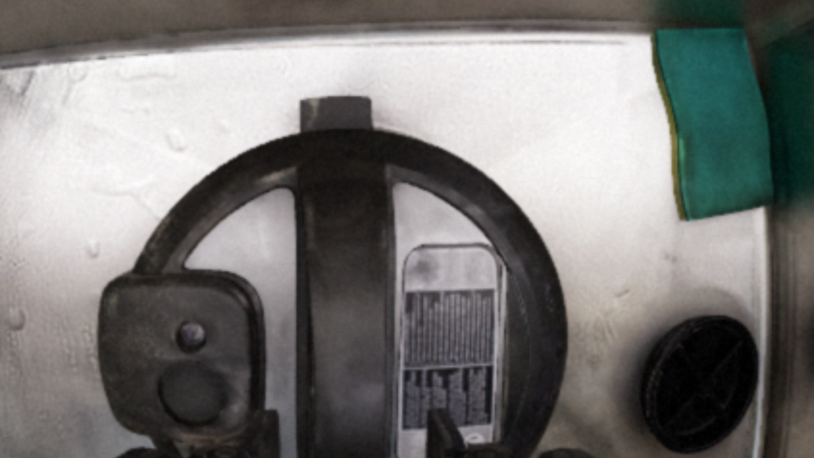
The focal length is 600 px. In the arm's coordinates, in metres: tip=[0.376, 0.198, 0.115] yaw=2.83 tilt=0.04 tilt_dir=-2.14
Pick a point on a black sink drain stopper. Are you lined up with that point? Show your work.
Black sink drain stopper: pixel (687, 418)
Going straight down, the gripper lands at: (352, 414)
Error right in the picture ≈ 0.203 m
Error up in the picture ≈ -0.052 m
Picture right, in the arm's axes = (cos(yaw), sin(yaw)) = (cos(2.83), sin(2.83)) = (-0.952, 0.307)
Picture up, in the arm's axes = (-sin(yaw), cos(yaw)) = (-0.307, -0.952)
Move = error right × picture right + error up × picture up = 0.203 × (-0.952, 0.307) + (-0.052) × (-0.307, -0.952) = (-0.177, 0.112) m
Goal = tip + move = (0.376, 0.198) + (-0.177, 0.112) = (0.199, 0.310) m
Distance to move = √((-0.177)² + 0.112²) = 0.209 m
Lined up (within 0.02 m)? 0.209 ≥ 0.02, so no
